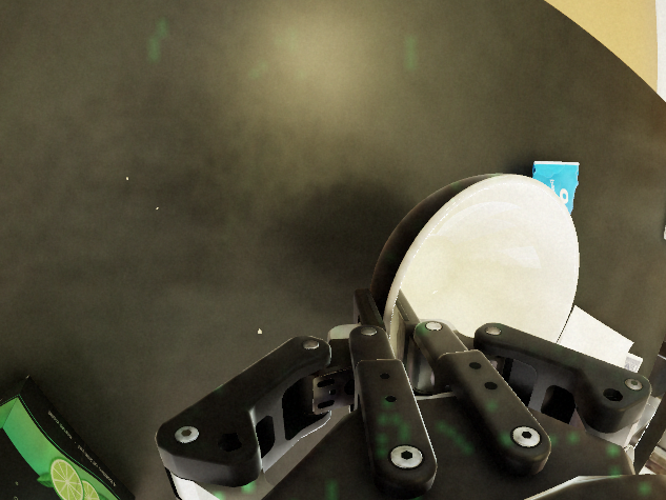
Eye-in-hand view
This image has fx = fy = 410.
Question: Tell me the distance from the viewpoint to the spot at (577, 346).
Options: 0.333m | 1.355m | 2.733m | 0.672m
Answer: 0.333m

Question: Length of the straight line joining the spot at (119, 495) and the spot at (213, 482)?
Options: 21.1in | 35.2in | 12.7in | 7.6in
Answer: 7.6in

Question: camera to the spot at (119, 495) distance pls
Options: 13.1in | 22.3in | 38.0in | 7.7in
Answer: 7.7in

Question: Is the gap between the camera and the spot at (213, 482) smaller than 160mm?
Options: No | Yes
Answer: Yes

